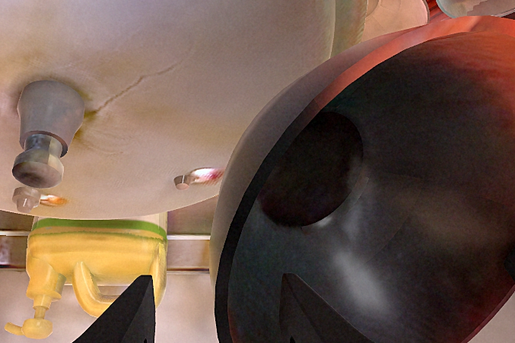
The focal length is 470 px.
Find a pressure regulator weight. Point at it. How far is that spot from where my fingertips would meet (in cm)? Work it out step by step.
Where the fingertips would meet: pixel (217, 294), depth ≈ 11.4 cm
Pressure regulator weight: pixel (52, 114), depth ≈ 20.2 cm
Forward = object depth - fingertip depth = 20.2 - 11.4 = 8.8 cm
Right of the fingertips ≈ -7.2 cm
Down from the fingertips ≈ -5.8 cm
Distance = √(forward² + right² + down²) = √(8.8² + (-7.2)² + (-5.8)²) = 12.8 cm
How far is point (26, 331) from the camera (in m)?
0.474
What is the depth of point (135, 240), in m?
0.514
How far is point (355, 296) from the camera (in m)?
0.177
